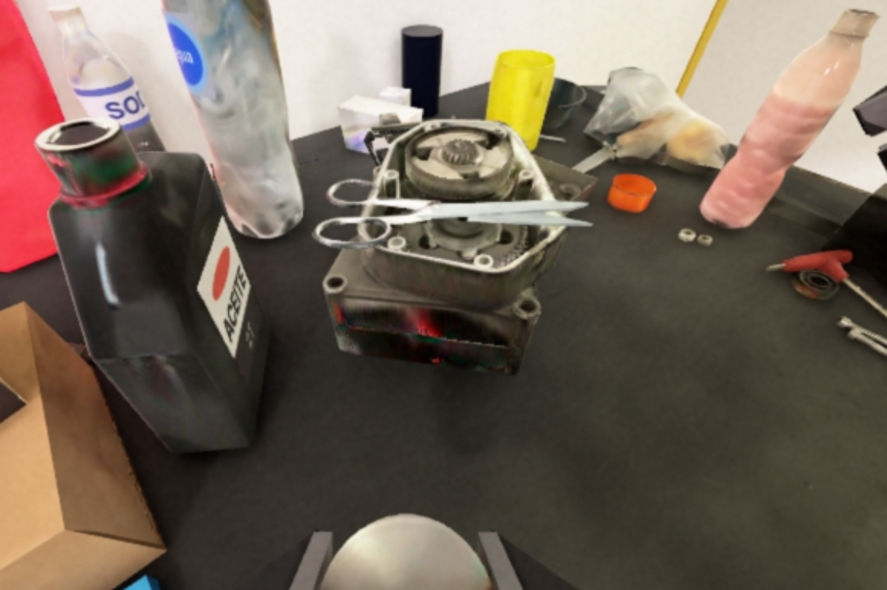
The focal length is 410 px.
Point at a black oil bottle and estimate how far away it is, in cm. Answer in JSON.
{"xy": [136, 280], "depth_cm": 21.1}
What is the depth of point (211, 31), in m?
0.33
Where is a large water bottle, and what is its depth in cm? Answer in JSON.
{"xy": [217, 51], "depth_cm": 33.9}
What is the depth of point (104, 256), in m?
0.20
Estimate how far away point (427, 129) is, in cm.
35.2
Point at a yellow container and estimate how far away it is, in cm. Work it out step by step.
Location: (511, 95)
Opposite edges: (489, 89), (547, 104)
Size in pixels = sqrt((547 - 489)**2 + (104 - 89)**2) = 60 px
Real size ~ 8.1 cm
Distance from the camera = focal length * real size / size in pixels = 410 * 8.1 / 60 = 55.4 cm
